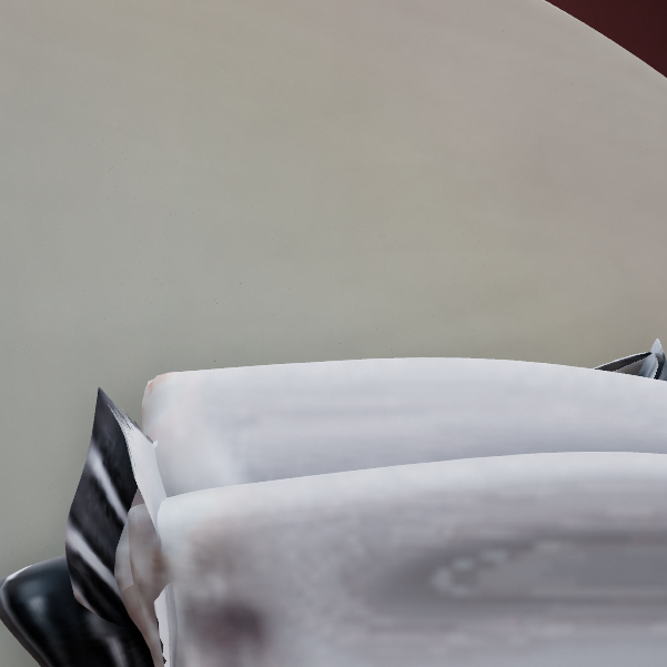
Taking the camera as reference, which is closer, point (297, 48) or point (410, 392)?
point (410, 392)

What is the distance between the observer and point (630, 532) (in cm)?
26.6

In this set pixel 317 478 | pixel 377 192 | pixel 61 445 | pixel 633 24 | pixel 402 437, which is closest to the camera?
pixel 317 478

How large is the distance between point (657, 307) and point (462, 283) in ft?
0.249

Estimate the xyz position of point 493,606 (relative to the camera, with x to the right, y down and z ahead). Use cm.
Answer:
(4.1, 7.0, 26.5)

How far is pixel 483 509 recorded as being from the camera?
10.19 inches

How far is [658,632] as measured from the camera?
274 millimetres

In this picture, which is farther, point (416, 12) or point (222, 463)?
point (416, 12)

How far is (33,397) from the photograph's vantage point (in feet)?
1.126

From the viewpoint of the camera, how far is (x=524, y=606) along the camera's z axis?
0.873 ft

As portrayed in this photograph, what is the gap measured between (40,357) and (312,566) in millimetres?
137

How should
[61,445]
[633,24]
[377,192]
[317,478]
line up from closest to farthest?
[317,478], [61,445], [377,192], [633,24]

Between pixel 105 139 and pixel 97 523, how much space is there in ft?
0.477

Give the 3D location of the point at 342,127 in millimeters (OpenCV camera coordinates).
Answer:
(3, -73, 380)

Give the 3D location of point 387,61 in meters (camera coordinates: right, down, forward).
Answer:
(0.020, -0.098, 0.387)

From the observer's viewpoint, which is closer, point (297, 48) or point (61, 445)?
point (61, 445)

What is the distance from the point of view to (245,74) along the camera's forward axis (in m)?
0.376

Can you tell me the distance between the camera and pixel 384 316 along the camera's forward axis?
1.217 feet

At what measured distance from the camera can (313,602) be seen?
10.09 inches

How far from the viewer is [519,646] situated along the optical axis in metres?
0.267

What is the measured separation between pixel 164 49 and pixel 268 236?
7.4 centimetres

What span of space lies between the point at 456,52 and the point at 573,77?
46 millimetres

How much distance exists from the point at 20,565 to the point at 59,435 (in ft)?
0.142
